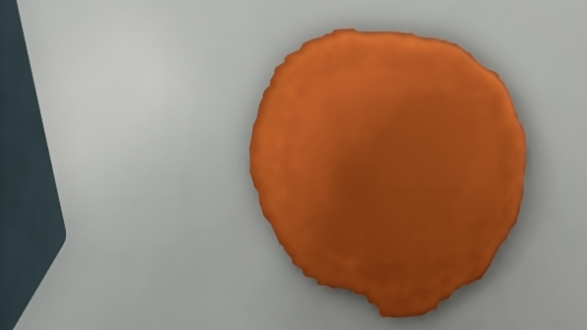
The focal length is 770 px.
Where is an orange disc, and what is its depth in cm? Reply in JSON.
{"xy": [383, 122], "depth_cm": 12.2}
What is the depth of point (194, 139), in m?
0.13
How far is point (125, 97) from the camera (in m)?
0.13
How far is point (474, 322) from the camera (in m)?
0.12
